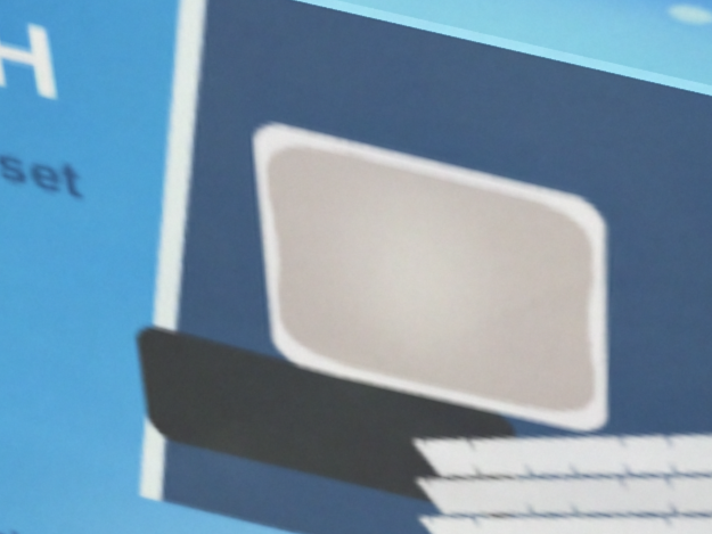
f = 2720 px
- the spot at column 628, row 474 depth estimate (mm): 345
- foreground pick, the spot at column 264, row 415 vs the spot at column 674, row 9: spot at column 674, row 9
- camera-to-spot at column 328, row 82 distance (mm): 315
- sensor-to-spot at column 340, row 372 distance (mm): 349
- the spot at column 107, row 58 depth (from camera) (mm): 326
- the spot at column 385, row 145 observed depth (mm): 318
